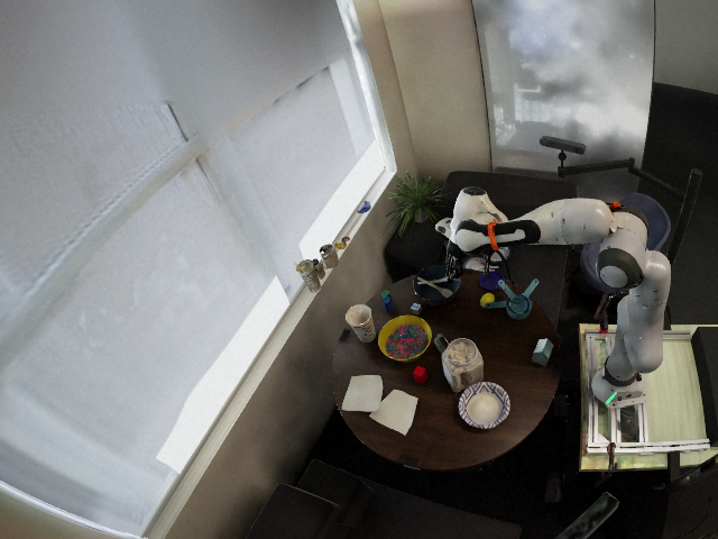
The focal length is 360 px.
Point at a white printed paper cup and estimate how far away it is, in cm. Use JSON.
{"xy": [364, 330], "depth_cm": 120.1}
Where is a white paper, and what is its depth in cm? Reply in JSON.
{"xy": [361, 392], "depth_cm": 112.6}
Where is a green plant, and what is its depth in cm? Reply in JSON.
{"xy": [419, 195], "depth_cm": 220.3}
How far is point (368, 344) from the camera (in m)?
1.256
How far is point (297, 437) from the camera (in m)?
1.804
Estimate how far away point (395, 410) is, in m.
1.050
